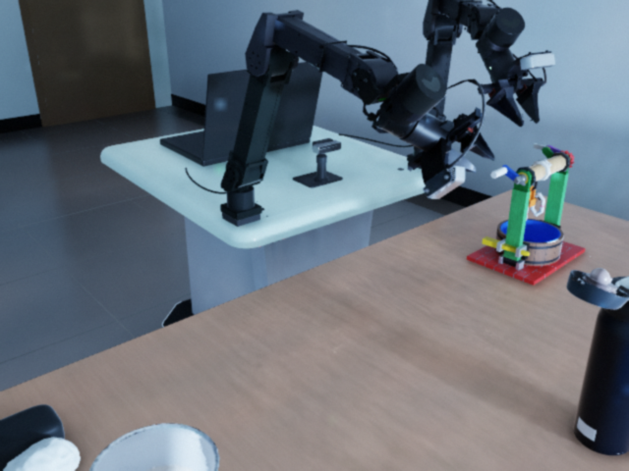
depth to the wooden cylinder at 563,164: 1.145 meters.
distance the wooden cylinder at 563,164 to the spot at 435,418: 0.594 meters.
nearer the camera, the spot at 435,418 or the vat at 544,236: The spot at 435,418.
camera-to-green post at 519,218 distance: 1.102 meters.
